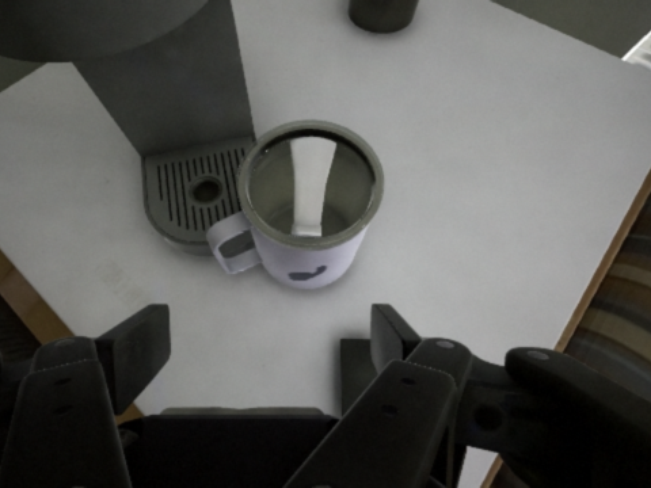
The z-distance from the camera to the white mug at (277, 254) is 0.20 meters.
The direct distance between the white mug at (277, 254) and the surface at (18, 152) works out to 0.32 meters.
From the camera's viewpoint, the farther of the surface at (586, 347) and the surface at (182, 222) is the surface at (586, 347).
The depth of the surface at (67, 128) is 0.32 meters.
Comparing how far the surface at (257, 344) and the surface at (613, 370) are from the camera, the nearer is the surface at (257, 344).
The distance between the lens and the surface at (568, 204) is 0.33 meters.
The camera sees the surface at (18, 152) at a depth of 0.30 meters.
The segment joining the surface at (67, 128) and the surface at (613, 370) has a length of 0.59 meters.
